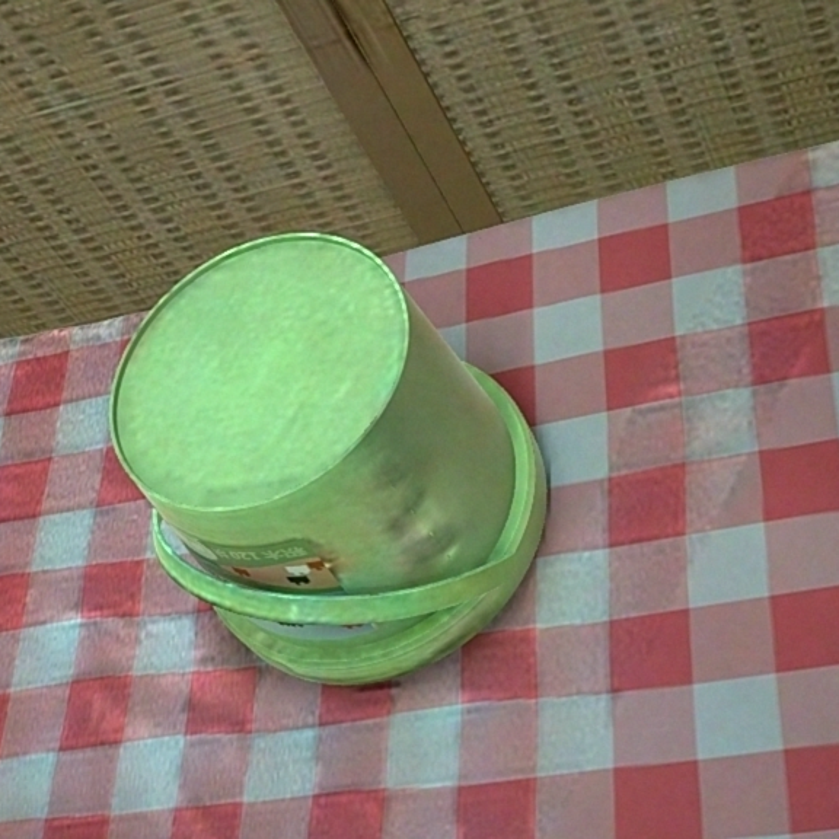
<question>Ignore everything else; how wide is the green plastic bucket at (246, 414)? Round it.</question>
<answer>It measures about 5in.</answer>
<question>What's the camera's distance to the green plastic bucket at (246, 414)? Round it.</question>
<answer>Roughly 26in from the viewpoint.</answer>
